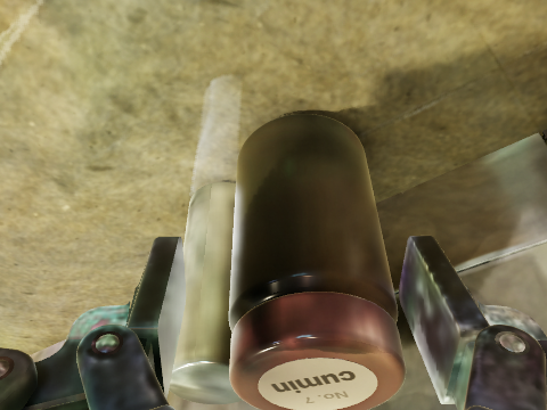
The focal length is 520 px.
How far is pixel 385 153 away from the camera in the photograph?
0.645 feet

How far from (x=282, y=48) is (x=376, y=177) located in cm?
6.7

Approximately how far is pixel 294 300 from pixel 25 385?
0.064m

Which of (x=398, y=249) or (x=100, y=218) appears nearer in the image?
(x=398, y=249)

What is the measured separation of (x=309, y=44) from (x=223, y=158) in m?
0.055

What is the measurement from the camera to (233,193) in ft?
0.659

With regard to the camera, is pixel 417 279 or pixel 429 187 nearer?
pixel 417 279

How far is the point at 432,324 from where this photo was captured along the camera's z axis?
120 mm

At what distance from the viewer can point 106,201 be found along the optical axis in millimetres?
213

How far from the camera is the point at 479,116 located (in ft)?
0.608

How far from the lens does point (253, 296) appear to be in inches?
5.39

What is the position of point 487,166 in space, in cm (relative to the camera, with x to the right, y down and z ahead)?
(7.9, -1.4, 19.5)

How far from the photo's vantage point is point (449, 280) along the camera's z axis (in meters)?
0.118

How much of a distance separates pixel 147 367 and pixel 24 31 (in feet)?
0.399

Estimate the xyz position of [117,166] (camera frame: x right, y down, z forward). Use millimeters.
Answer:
(-60, -15, 199)

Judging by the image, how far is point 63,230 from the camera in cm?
22.5

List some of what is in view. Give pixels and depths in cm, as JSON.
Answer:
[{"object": "dark canister", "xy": [319, 238], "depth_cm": 14.0}]
